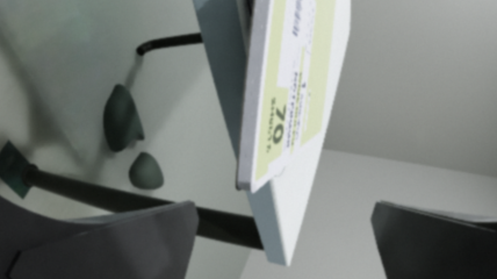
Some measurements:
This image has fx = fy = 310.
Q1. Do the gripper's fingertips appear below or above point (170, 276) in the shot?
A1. above

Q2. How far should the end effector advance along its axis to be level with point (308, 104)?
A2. about 6 in

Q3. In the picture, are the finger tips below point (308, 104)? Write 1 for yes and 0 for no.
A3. 1

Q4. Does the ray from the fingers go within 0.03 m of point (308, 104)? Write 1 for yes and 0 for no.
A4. 0

